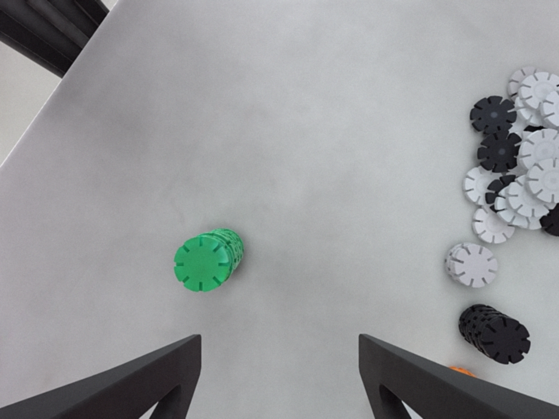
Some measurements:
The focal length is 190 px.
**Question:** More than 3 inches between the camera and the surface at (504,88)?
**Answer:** yes

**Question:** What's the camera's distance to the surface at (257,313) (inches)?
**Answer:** about 6.1 inches

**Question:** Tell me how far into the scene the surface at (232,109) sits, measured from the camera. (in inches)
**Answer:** about 6.2 inches

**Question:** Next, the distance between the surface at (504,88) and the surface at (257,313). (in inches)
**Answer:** about 10.8 inches

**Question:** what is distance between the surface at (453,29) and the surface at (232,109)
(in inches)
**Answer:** about 7.7 inches

